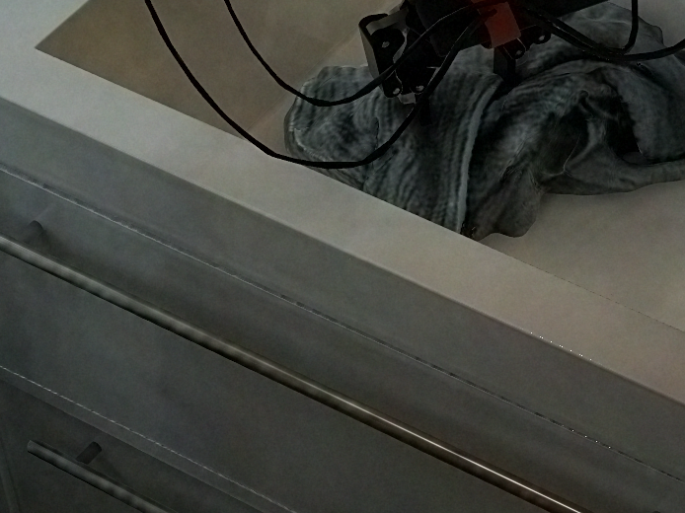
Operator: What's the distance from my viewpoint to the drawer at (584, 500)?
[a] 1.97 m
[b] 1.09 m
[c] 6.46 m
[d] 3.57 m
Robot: [a] 1.97 m
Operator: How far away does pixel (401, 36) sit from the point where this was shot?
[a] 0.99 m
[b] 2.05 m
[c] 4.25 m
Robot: [b] 2.05 m
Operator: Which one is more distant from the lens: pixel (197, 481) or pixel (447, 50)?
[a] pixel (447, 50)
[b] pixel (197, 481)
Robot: [b] pixel (197, 481)
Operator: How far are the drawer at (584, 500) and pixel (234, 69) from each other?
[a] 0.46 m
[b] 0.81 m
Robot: [a] 0.46 m
